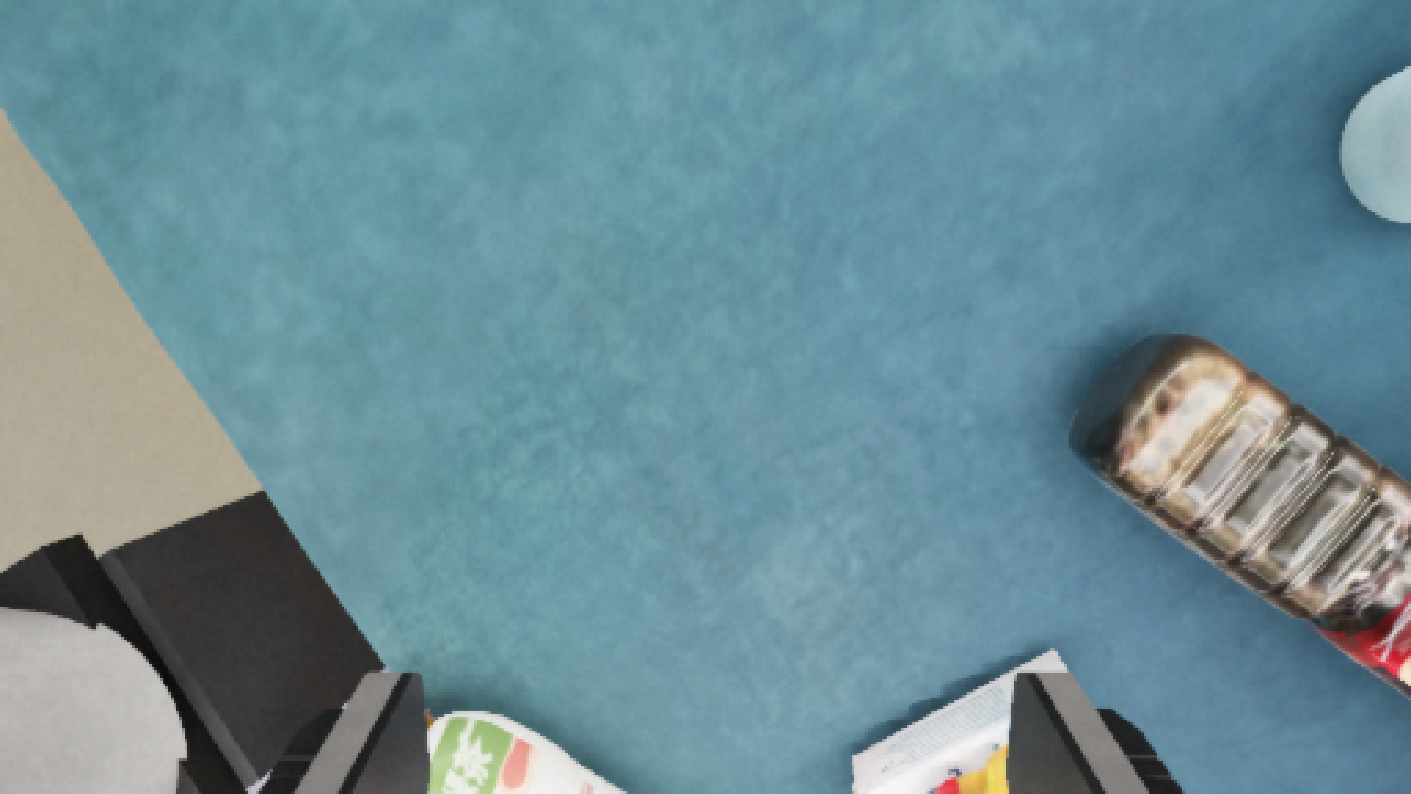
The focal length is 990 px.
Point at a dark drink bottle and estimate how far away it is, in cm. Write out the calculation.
Position in the image: (1167, 420)
Edges: (1228, 575), (1333, 427)
Size in the image = sqrt((1333 - 1228)^2 + (575 - 427)^2) = 181 px
Physical size ≈ 6.7 cm
Depth = focal length * physical size / size in the image = 990 * 6.7 / 181 = 36.6 cm
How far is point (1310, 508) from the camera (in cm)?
36.9
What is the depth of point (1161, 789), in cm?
12.1
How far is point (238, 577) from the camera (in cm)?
57.5
